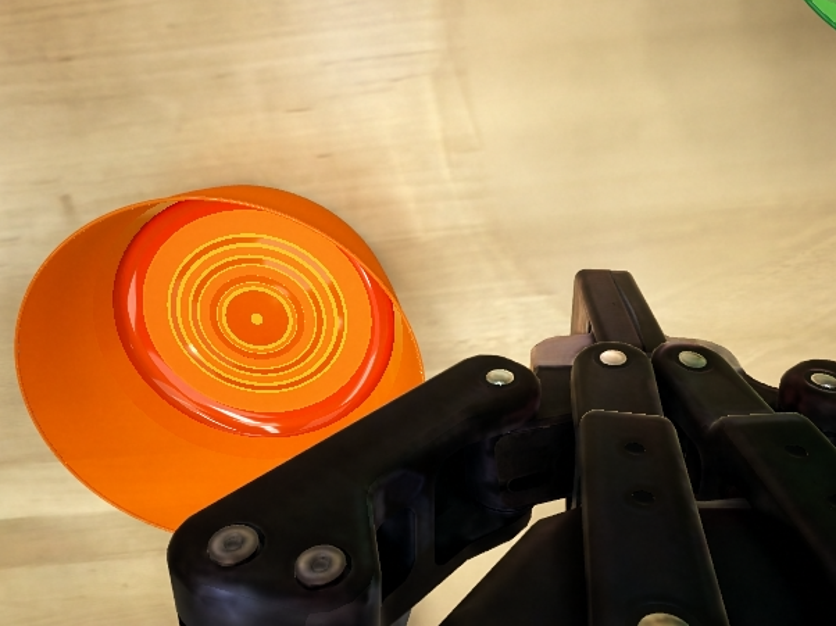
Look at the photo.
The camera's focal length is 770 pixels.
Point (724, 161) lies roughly 0.107 m from the fingertips.
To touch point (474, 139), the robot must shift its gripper 0.024 m left, 0.015 m up and 0.091 m forward.
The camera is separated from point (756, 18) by 0.228 m.
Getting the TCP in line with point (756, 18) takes 0.058 m right and 0.051 m up.
